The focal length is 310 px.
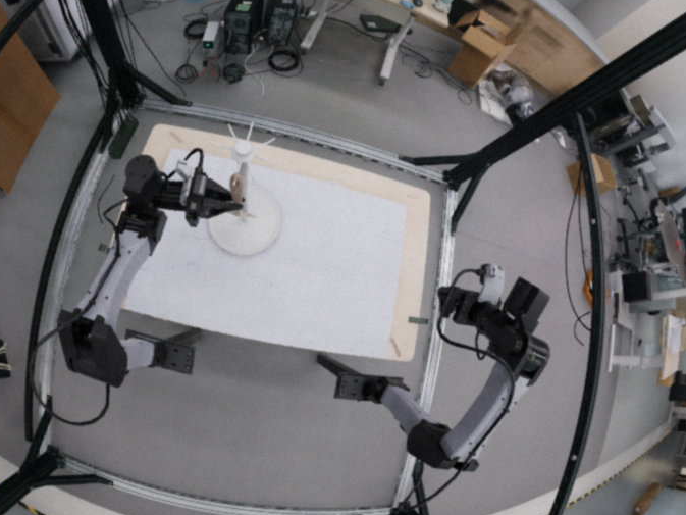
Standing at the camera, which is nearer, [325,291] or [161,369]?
[325,291]

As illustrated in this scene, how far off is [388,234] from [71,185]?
64.53 inches

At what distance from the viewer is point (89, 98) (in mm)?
1294

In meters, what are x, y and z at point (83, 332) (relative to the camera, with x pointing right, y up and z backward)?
(-0.390, -0.115, -0.344)

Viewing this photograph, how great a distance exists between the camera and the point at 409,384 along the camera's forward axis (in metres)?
1.60

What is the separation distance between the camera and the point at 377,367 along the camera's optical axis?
1.57m

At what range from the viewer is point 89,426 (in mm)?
1059

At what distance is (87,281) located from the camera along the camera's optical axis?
46.96 inches

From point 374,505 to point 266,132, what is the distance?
2239 mm

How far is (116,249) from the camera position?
407 millimetres

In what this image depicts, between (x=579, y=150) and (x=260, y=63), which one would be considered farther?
(x=260, y=63)

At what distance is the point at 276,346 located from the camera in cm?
143.8

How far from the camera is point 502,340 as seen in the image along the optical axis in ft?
1.44

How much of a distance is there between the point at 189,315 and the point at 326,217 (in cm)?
48.9

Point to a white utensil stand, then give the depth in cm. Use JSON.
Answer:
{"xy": [258, 229], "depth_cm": 85.0}

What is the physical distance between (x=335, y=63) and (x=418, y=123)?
692mm

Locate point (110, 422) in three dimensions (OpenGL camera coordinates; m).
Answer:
(-1.169, -0.843, -1.108)
